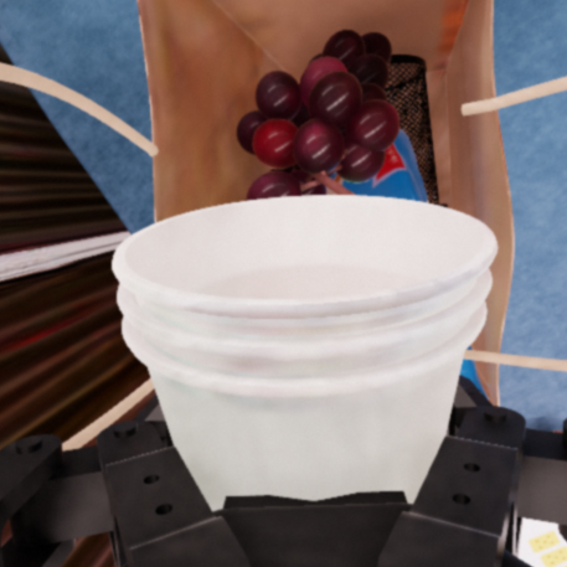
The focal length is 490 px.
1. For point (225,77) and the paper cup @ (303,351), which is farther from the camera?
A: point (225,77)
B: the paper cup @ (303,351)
A
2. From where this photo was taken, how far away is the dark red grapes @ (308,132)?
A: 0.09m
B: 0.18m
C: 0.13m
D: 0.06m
B
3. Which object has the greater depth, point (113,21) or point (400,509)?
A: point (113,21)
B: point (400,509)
A
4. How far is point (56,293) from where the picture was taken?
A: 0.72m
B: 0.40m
A
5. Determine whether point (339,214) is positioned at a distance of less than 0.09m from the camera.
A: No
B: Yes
A
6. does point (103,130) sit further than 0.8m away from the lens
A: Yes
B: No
B
